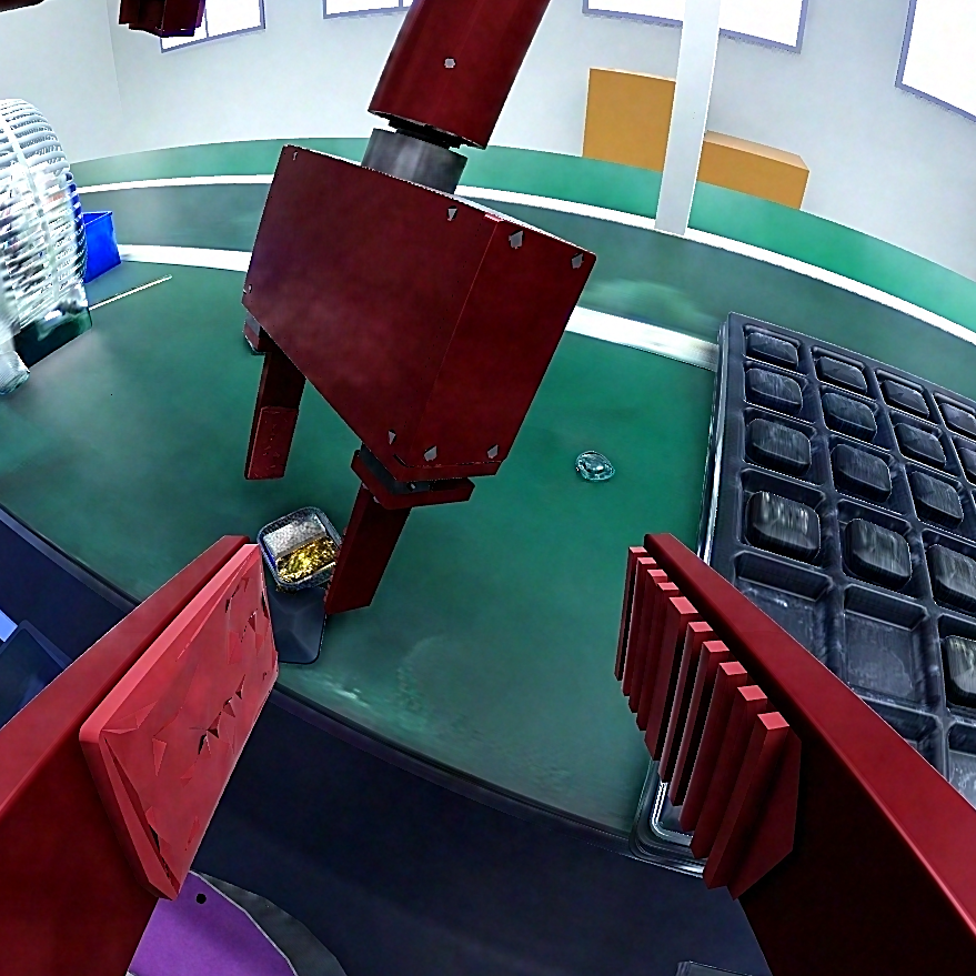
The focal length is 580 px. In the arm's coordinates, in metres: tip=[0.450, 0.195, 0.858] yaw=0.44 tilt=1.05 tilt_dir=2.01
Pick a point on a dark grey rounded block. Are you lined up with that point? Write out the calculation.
Dark grey rounded block: pixel (872, 544)
Where the gripper would land, going straight down: (461, 920)
Offset right in the image ≈ 0.225 m
Offset up in the image ≈ 0.115 m
Image right, in the arm's axes = (cos(yaw), sin(yaw)) = (cos(0.44), sin(0.44)) = (0.905, 0.426)
Image up, in the arm's axes = (-sin(yaw), cos(yaw)) = (-0.426, 0.905)
Move = offset right × image right + offset up × image up = 0.225 × (0.905, 0.426) + 0.115 × (-0.426, 0.905) = (0.155, 0.200) m
New position = tip + move = (0.450, 0.195) + (0.155, 0.200) = (0.605, 0.395) m
Length of the move = √(0.155² + 0.200²) = 0.253 m
Lined up (within 0.02 m)? 0.253 ≥ 0.02, so no
